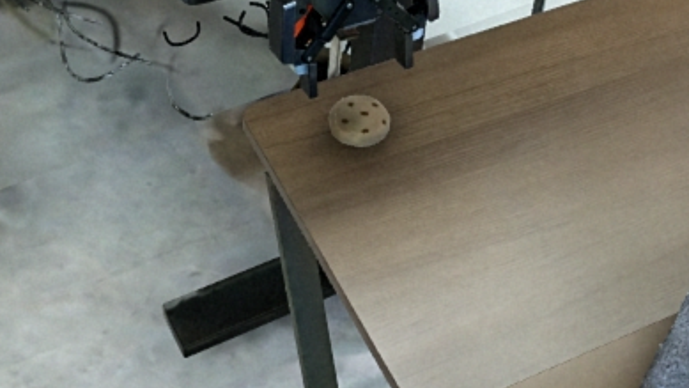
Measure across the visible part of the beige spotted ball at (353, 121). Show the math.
True size ≈ 5.3 cm
Endpoints: (329, 121), (389, 121)
Size in pixels = 389 − 329 = 60 px
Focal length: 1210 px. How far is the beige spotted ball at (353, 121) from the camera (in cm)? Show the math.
Distance = focal length × true size / size in pixels = 1210 × 5.3 / 60 = 106.9 cm
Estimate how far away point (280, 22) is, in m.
0.984
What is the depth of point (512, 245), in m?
1.012
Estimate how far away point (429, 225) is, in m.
1.021
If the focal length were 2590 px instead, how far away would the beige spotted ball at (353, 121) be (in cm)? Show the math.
Distance = focal length × true size / size in pixels = 2590 × 5.3 / 60 = 228.8 cm
